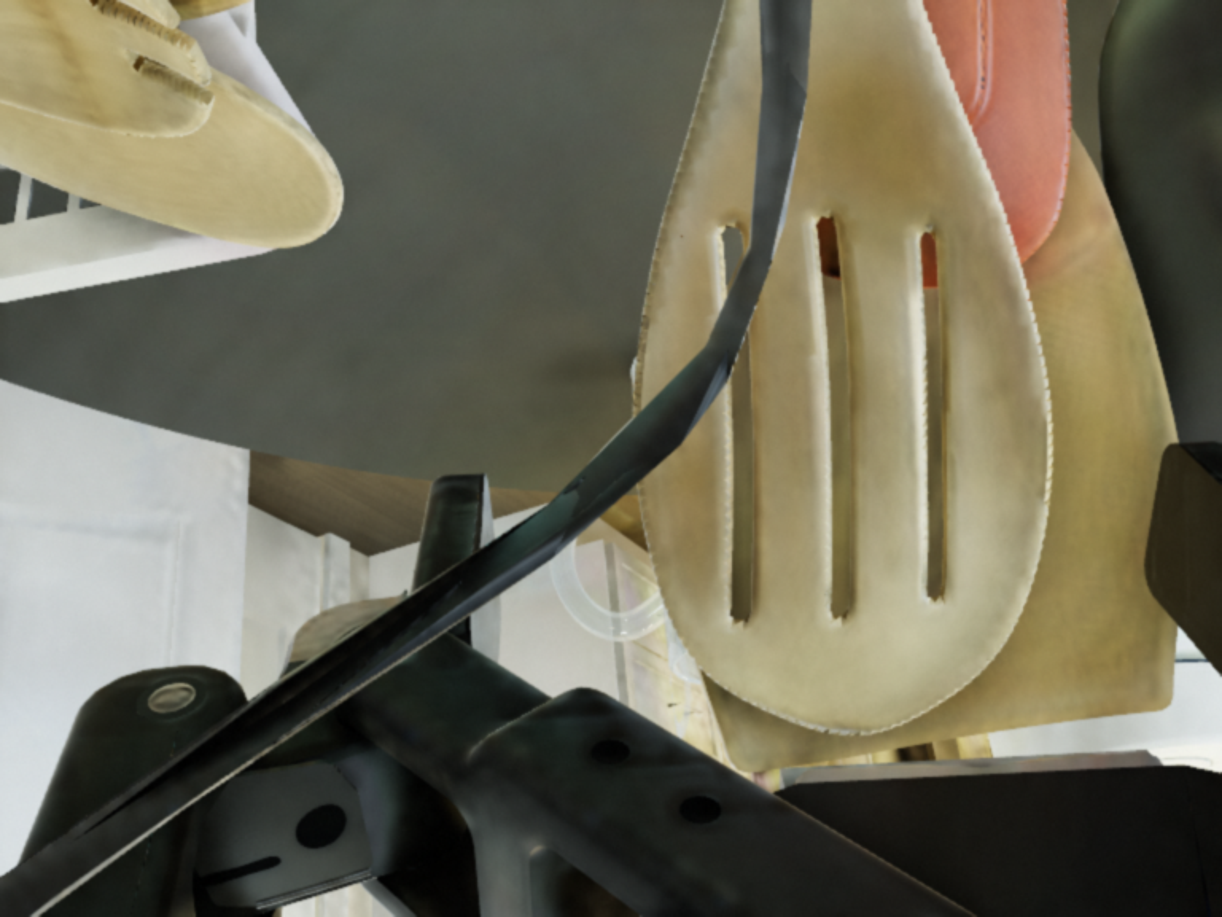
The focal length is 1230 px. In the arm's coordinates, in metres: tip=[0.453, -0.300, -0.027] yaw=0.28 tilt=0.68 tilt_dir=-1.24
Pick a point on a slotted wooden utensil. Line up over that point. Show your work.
Slotted wooden utensil: pixel (860, 153)
Spot straight below the gripper: (800, 456)
Error right in the image ≈ 0.010 m
Error up in the image ≈ 0.023 m
Image right, in the arm's axes = (cos(yaw), sin(yaw)) = (cos(0.28), sin(0.28)) = (0.961, 0.276)
Image up, in the arm's axes = (-sin(yaw), cos(yaw)) = (-0.276, 0.961)
Move = error right × image right + error up × image up = 0.010 × (0.961, 0.276) + 0.023 × (-0.276, 0.961) = (0.003, 0.025) m
New position = tip + move = (0.453, -0.300) + (0.003, 0.025) = (0.456, -0.275) m
Distance to move = √(0.003² + 0.025²) = 0.025 m
Lined up already (within 0.02 m)? 0.025 ≥ 0.02, so no
